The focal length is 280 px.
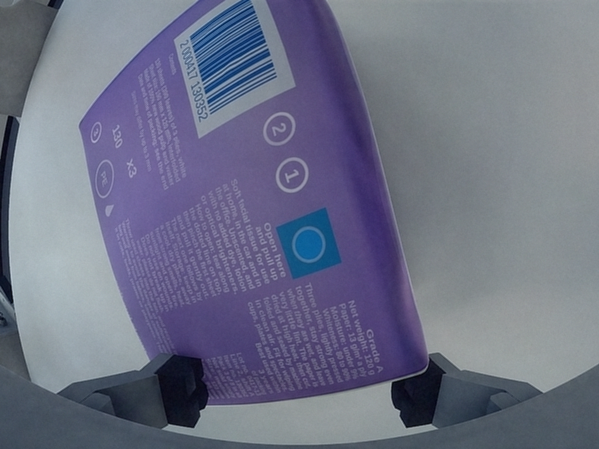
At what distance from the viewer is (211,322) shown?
7.4 centimetres

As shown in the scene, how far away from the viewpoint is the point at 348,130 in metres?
0.060

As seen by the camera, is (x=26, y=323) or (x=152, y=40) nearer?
(x=152, y=40)

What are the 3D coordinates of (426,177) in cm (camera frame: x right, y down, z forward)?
(5.6, -2.1, 11.5)

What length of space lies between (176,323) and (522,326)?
0.518ft

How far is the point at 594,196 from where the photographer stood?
91 millimetres

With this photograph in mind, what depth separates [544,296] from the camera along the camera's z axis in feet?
0.342

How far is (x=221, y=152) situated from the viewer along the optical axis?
0.219 ft

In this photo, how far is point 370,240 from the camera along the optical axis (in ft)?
0.204

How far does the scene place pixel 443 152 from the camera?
11.2 centimetres

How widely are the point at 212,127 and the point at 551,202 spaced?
0.150 meters

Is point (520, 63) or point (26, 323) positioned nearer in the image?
point (520, 63)

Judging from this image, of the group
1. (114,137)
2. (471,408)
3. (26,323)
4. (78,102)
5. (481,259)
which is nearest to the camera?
(471,408)

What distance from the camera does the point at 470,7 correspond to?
3.82 inches

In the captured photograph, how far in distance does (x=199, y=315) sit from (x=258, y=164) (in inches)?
1.79

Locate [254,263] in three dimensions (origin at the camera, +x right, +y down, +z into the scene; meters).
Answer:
(-0.011, 0.010, 0.069)

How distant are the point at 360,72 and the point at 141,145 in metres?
0.099

